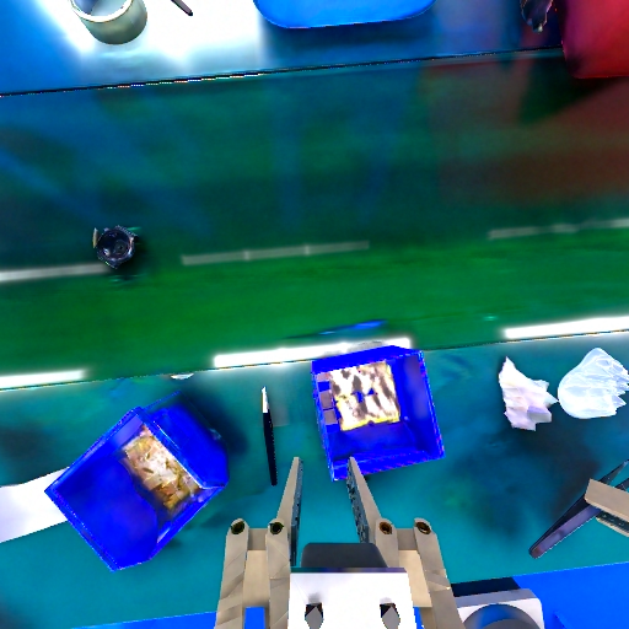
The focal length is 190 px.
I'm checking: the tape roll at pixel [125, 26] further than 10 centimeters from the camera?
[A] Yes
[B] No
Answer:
A
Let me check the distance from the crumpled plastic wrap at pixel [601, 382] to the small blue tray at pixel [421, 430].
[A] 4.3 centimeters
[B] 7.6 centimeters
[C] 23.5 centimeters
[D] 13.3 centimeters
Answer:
C
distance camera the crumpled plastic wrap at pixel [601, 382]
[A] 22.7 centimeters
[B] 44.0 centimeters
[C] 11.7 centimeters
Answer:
A
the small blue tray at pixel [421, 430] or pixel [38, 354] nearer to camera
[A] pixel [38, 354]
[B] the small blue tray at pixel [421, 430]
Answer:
B
